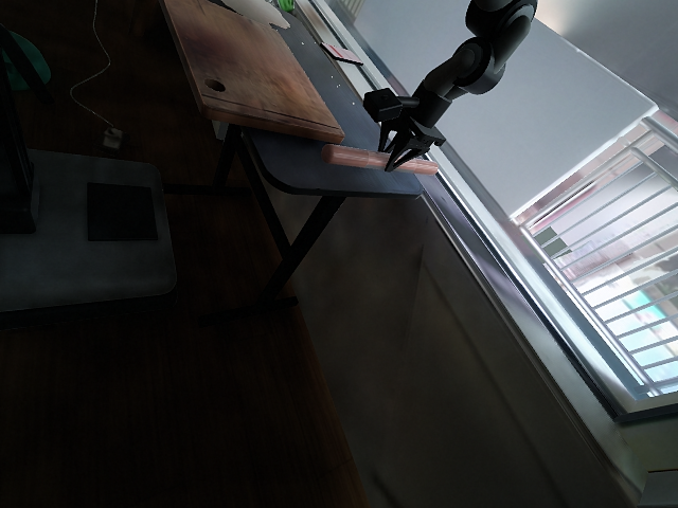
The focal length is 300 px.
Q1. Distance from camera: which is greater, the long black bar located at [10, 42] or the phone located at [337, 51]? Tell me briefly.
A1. The long black bar sits farther back.

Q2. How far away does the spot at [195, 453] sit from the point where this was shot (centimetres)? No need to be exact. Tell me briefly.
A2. It's roughly 75 cm from the lens.

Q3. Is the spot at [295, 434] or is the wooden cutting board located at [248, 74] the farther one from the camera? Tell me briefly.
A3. The spot at [295, 434] is the more distant one.

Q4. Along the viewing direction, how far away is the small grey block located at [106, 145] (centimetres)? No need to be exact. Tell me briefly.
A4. 113 cm.

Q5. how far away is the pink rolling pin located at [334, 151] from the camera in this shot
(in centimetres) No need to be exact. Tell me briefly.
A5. Close to 45 cm.

